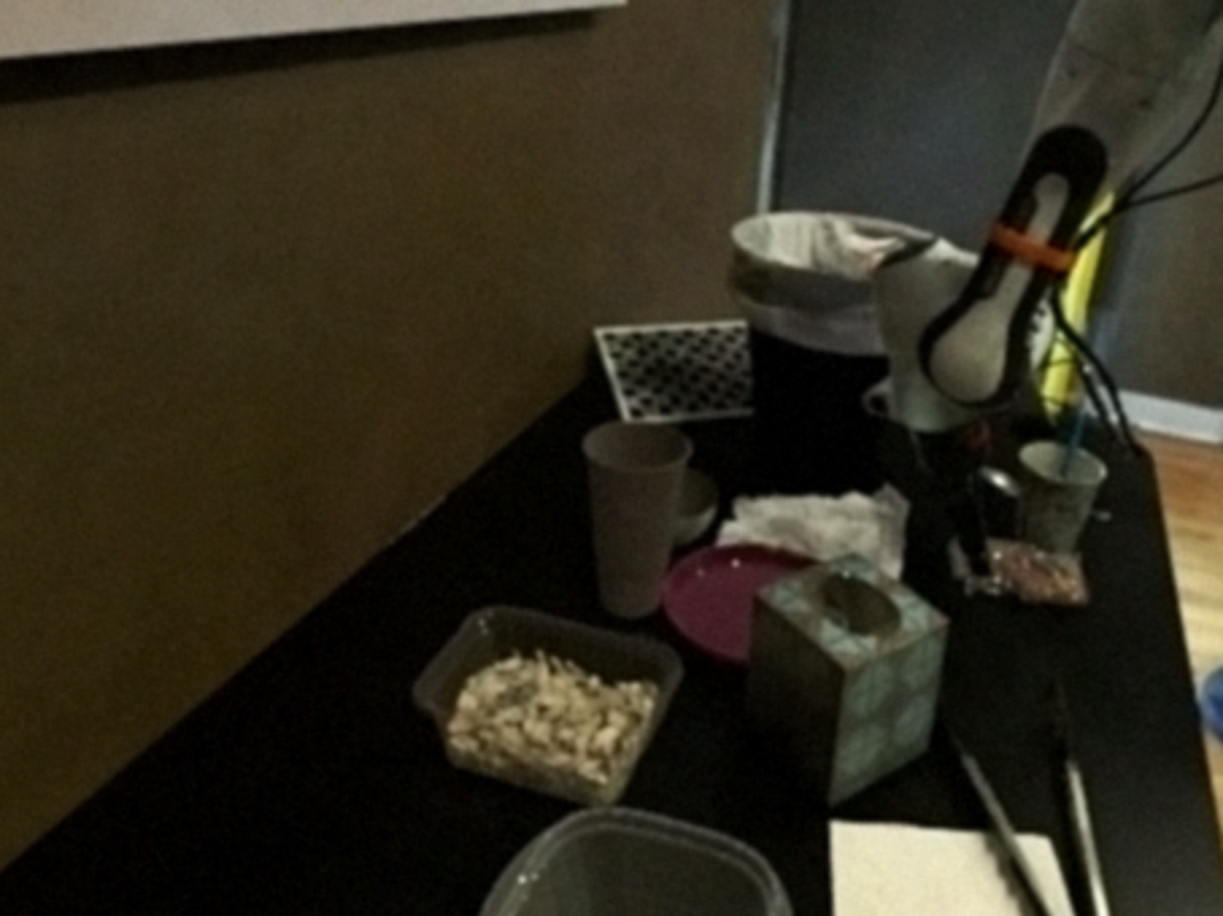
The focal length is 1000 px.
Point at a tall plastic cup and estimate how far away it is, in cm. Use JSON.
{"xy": [633, 544], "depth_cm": 91.2}
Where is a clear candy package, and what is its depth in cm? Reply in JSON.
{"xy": [1032, 582], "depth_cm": 104.1}
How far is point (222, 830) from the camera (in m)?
0.703
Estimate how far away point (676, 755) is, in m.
0.803
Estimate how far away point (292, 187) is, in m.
0.815
